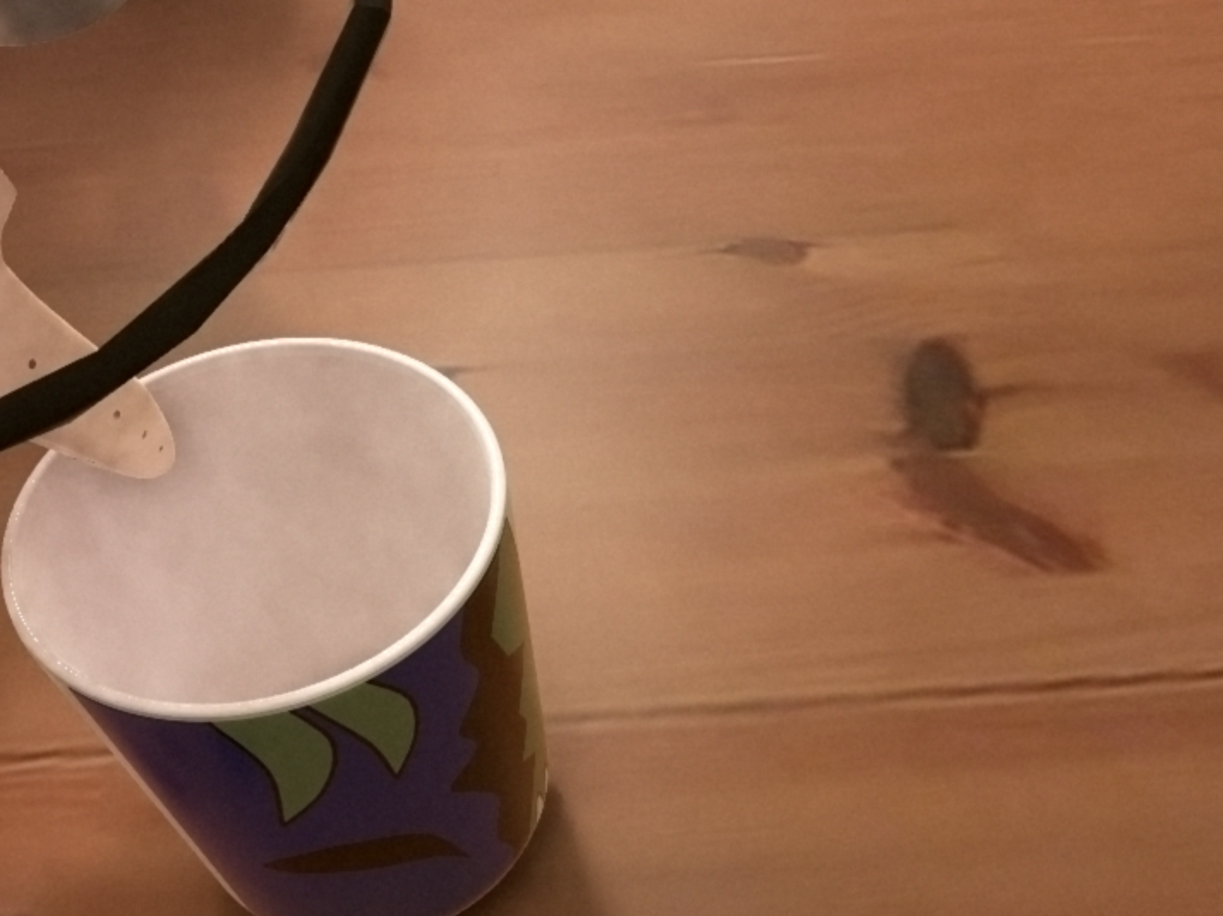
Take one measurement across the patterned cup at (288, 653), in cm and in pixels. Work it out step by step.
Physical span ≈ 7.9 cm
Edges: (135, 781), (507, 473)
Span in the image = sqrt((507 - 135)^2 + (781 - 473)^2) = 483 px
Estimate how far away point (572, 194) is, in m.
0.450
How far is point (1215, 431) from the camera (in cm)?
39.0
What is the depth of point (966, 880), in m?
0.319
